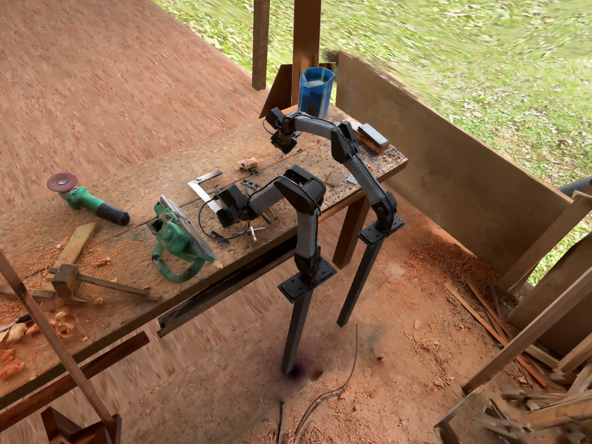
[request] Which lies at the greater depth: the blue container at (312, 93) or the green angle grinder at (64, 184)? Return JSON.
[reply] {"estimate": "blue container"}
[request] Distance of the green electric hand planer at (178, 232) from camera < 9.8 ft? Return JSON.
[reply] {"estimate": true}
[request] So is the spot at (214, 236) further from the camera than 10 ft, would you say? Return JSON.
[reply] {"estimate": false}
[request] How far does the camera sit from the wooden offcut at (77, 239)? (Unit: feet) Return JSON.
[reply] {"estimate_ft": 4.4}
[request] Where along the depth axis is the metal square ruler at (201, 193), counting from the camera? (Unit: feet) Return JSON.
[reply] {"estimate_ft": 5.0}
